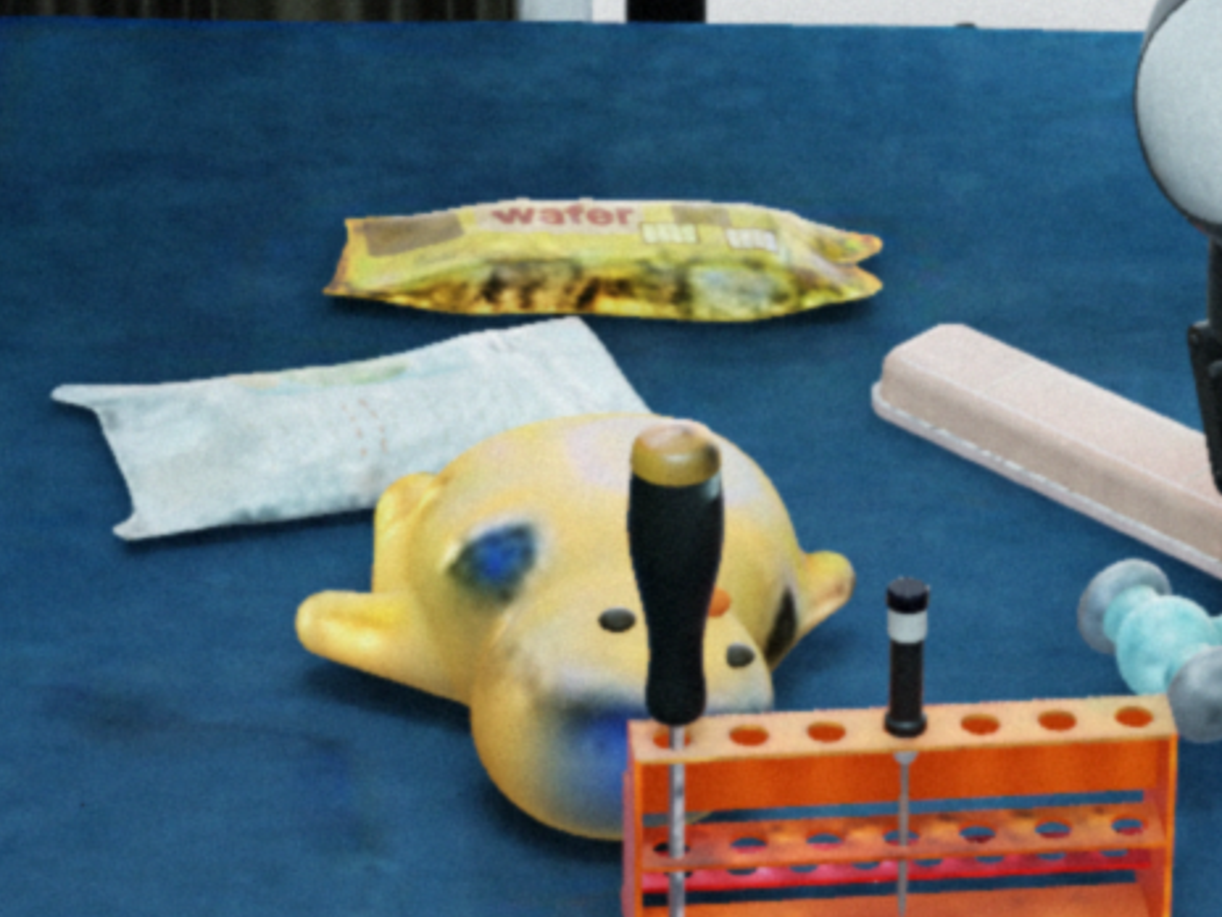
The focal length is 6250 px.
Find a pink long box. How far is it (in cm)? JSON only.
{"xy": [1141, 451], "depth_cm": 226.9}
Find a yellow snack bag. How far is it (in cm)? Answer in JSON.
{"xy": [559, 259], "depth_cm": 239.0}
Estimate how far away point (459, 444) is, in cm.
227.1
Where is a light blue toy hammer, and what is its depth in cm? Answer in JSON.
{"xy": [1131, 620], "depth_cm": 209.4}
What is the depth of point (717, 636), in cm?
207.0
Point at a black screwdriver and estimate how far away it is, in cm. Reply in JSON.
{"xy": [667, 488], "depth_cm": 192.1}
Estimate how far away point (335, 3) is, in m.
2.82
